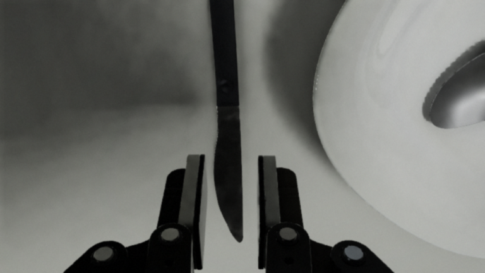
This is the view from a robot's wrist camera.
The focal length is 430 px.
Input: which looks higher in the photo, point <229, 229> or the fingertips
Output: the fingertips
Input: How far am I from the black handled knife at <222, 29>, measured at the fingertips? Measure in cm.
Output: around 7.1 cm
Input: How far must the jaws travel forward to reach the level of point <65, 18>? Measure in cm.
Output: around 6.4 cm
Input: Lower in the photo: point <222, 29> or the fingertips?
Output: the fingertips
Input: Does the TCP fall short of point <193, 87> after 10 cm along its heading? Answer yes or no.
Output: no
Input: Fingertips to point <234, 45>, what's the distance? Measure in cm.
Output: around 6.7 cm
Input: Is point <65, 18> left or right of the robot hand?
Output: left
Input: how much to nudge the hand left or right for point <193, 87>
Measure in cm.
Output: 2.1 cm to the left
